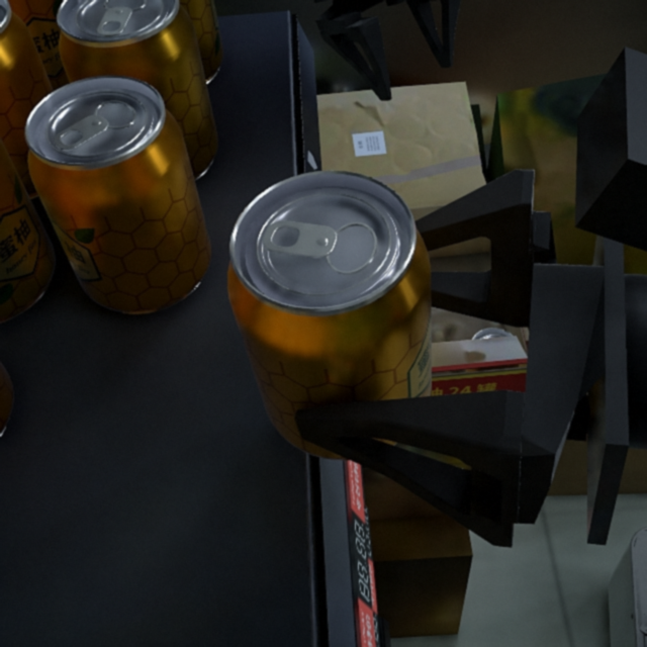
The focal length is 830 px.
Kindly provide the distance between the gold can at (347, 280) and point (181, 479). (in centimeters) 13.2
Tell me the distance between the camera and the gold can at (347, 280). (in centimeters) 24.5
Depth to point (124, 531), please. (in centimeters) 32.1
